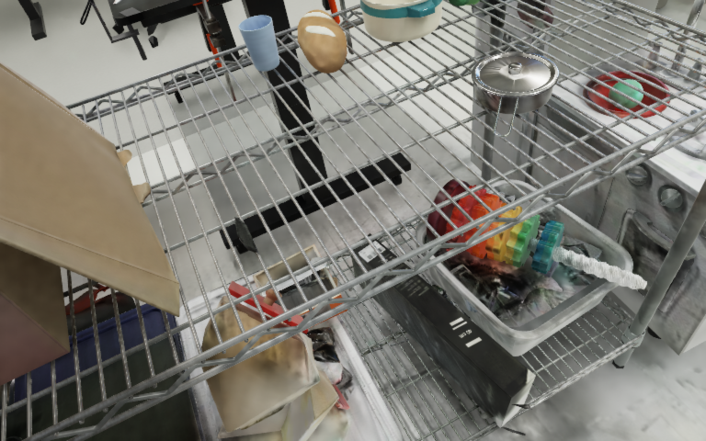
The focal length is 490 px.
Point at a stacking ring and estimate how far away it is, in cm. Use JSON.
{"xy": [545, 244], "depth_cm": 89.6}
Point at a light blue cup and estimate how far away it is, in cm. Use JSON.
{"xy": [263, 60], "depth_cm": 71.8}
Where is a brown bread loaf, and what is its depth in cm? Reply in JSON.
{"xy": [322, 37], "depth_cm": 68.4}
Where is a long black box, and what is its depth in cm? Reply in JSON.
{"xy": [409, 303], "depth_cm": 96.8}
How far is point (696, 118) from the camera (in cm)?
52.4
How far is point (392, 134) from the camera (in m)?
1.78
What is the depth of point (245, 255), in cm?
147.4
